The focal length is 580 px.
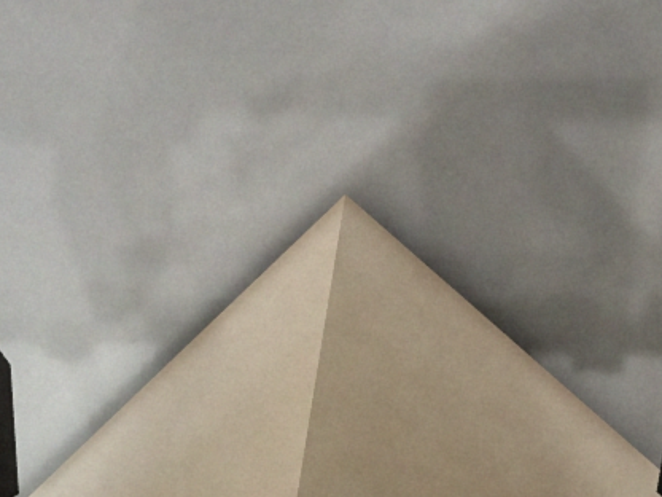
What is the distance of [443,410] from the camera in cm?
6.2

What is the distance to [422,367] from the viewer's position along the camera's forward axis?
0.07 meters

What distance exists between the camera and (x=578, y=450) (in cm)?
8.1

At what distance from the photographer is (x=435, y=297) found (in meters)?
0.08

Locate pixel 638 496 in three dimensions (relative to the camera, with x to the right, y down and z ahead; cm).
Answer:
(4.9, 3.9, 8.7)

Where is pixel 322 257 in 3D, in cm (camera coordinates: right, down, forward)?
(0.0, 0.2, 7.1)

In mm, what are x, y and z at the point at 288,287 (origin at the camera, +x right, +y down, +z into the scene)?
(-5, 6, 74)

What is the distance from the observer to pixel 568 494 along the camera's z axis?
7.0 cm

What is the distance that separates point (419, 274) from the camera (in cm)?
8.2

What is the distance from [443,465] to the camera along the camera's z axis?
0.06m

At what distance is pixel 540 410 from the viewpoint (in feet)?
0.27

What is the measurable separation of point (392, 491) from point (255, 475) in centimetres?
1.1

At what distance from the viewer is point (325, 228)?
3.08 inches
